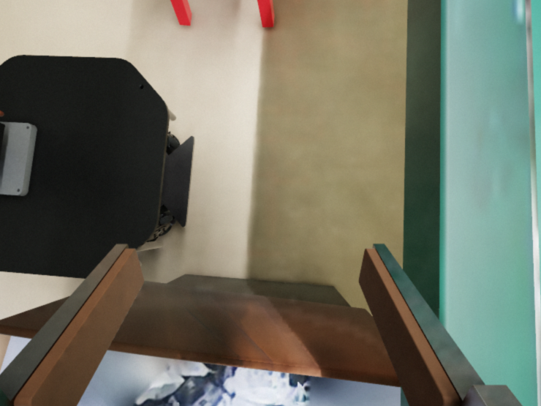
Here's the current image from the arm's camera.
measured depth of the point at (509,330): 15.4 cm.
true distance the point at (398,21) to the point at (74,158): 109.2 cm.
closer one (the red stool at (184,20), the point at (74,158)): The point at (74,158).
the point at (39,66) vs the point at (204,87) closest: The point at (39,66).
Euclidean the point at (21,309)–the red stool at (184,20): 114.2 cm.
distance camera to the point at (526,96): 16.5 cm.
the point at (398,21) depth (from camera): 95.6 cm.
